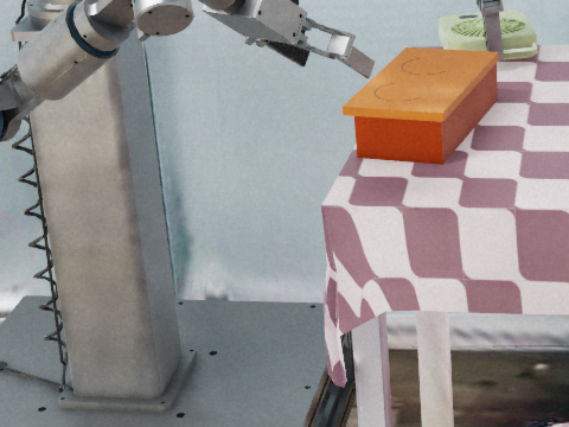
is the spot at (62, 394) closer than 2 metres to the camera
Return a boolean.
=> False
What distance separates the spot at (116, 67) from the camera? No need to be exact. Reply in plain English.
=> Depth: 2.1 metres.
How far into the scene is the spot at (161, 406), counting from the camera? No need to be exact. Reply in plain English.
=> The depth is 2.3 metres.
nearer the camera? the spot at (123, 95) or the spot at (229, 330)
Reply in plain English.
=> That's the spot at (123, 95).
